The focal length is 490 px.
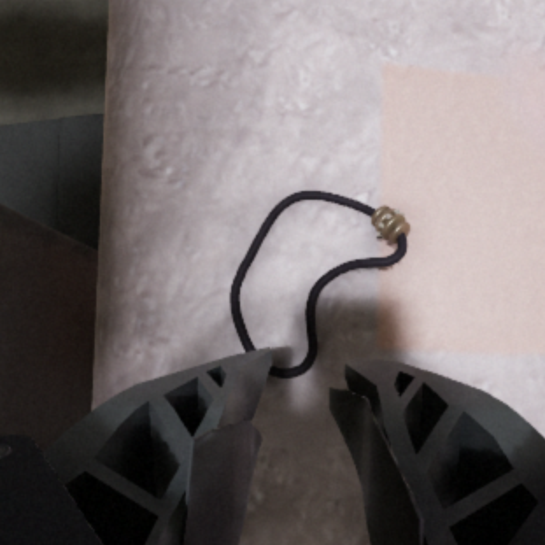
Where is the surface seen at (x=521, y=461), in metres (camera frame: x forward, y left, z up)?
(0.067, -0.035, -0.026)

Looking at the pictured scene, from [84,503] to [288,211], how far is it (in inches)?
4.74

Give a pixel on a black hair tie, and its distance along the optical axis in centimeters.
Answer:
(386, 228), 15.8 centimeters

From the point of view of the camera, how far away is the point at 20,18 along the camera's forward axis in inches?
31.47

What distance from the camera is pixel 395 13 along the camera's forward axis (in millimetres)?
183

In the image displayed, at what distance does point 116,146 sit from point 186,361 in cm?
8.4

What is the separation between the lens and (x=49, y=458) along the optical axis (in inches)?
2.83

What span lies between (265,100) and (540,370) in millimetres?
136

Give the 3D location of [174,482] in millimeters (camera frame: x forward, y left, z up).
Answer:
(66, 12, -26)

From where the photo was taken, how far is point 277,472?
0.529ft

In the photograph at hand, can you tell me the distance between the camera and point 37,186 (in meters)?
0.688

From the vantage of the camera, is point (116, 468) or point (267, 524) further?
point (267, 524)

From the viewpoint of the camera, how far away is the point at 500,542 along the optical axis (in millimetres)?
64

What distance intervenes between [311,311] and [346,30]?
109mm

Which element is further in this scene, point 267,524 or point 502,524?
point 267,524

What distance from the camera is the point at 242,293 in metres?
0.171

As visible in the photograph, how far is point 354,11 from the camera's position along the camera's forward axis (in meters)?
0.185
